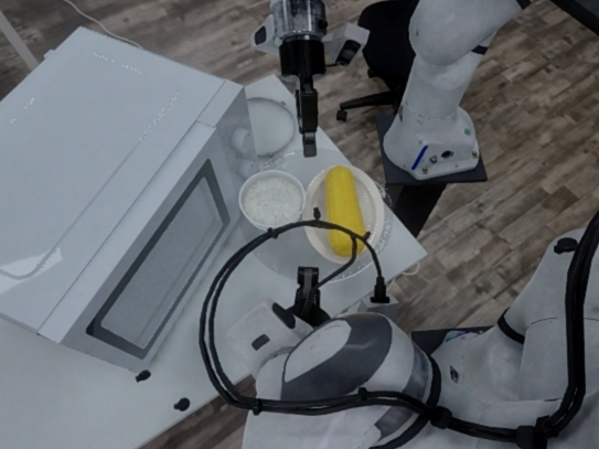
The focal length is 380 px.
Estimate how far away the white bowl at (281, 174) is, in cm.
56.7
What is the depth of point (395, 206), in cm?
103.5
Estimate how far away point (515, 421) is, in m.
0.282
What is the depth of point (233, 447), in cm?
132.0
